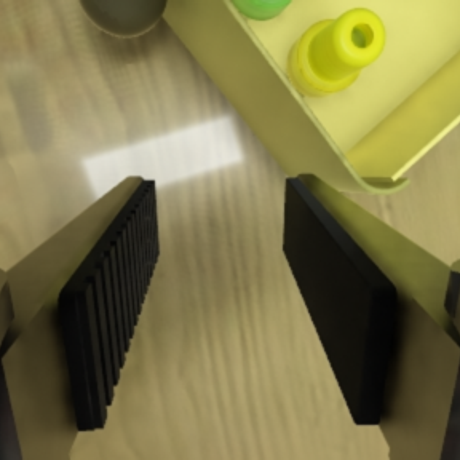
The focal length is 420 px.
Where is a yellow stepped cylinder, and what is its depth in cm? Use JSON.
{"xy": [331, 53], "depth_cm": 13.9}
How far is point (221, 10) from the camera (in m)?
0.115
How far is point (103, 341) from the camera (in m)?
0.056
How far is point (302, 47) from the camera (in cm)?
15.5
